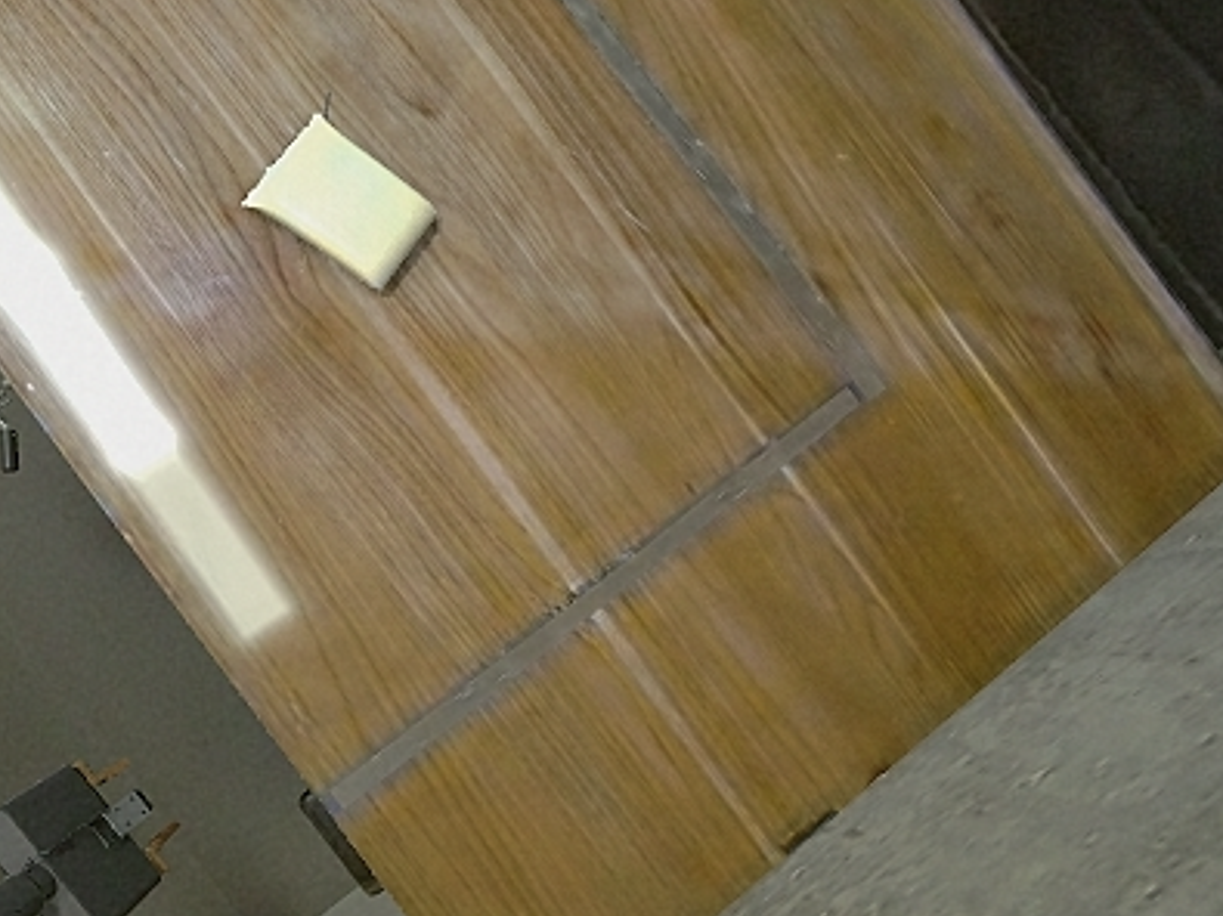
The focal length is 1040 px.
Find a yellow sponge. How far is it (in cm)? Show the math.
Pixel: (382, 227)
Edges: (279, 158), (408, 255)
Size in the image = √((408 − 279)² + (255 − 158)²) = 161 px
Real size ≈ 10.7 cm
Depth = focal length × real size / size in the image = 1040 × 10.7 / 161 = 69.1 cm
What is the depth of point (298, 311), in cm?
70.0
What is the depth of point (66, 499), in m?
1.494
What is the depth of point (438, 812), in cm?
67.9
